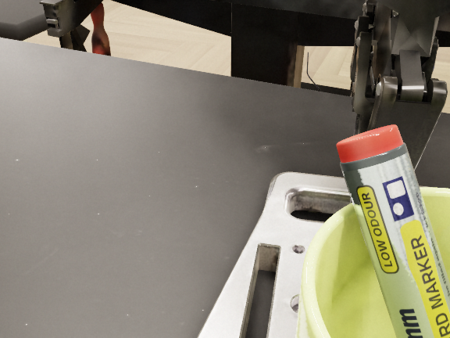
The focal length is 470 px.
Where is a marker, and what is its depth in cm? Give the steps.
Location: (407, 262)
Endpoints: (368, 250), (432, 229)
Size in the image = √((432 − 368)² + (250 − 229)²) = 67 px
Actual size ≈ 1.7 cm
Depth = focal length × actual size / size in the image = 470 × 1.7 / 67 = 11.9 cm
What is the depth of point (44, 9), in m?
0.576
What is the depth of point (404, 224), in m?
0.120
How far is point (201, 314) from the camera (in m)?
0.247
